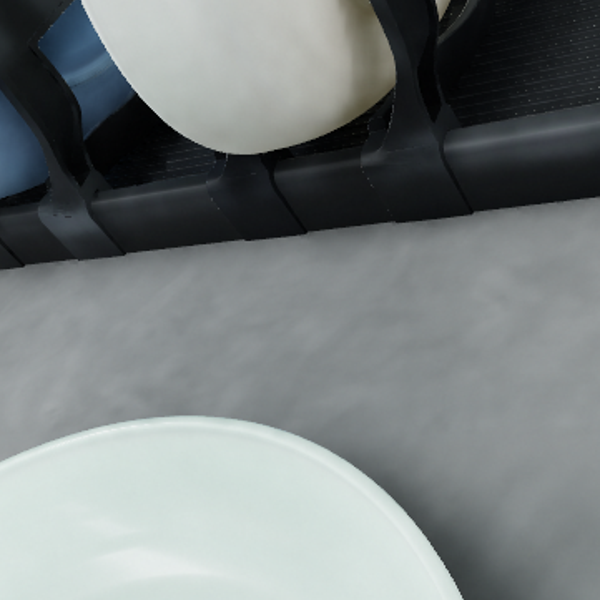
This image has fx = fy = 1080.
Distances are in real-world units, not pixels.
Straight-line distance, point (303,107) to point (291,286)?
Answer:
around 5.1 centimeters
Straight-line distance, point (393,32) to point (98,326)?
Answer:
around 12.8 centimeters
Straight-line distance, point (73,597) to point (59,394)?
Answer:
around 8.3 centimeters
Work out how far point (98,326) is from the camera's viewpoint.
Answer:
around 31.0 centimeters
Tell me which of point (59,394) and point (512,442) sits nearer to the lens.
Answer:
point (512,442)
